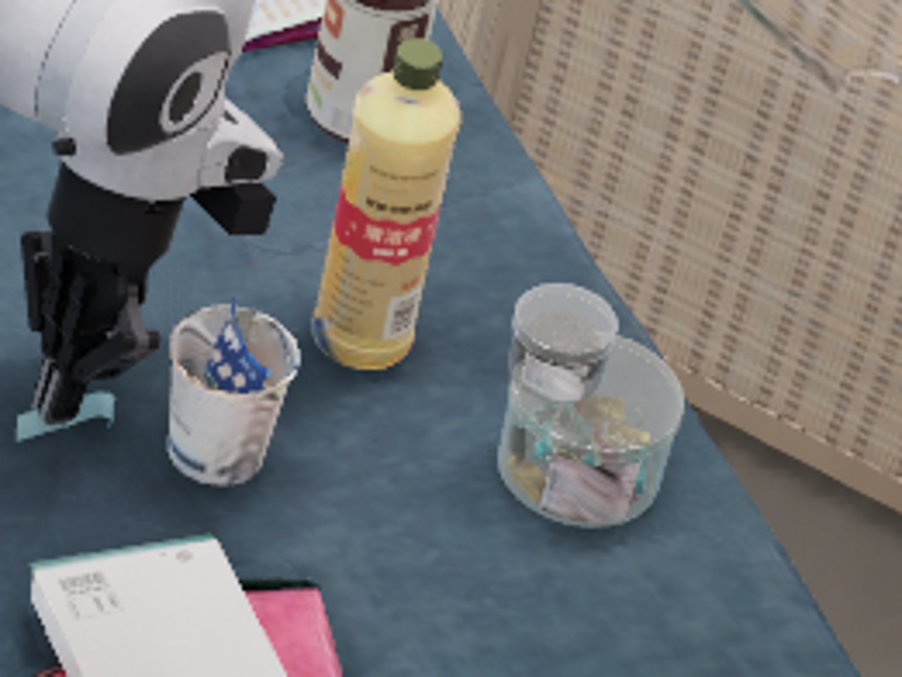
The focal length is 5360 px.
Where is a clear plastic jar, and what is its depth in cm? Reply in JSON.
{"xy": [527, 461], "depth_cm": 317.7}
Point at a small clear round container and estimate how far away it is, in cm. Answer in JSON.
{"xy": [585, 385], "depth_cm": 316.3}
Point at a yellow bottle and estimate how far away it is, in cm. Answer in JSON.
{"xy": [374, 302], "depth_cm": 322.7}
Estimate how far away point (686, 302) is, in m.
4.297
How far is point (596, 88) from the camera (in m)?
4.226
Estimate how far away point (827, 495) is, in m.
4.326
